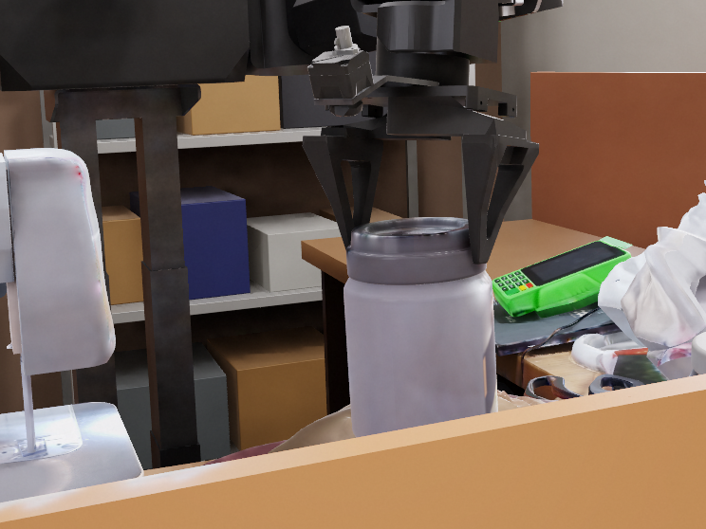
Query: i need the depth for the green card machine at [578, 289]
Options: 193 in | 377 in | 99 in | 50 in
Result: 50 in
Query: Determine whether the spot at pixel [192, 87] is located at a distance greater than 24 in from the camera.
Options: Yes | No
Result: Yes
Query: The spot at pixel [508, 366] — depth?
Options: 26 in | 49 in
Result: 49 in
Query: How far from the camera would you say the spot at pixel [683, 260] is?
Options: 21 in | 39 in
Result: 39 in
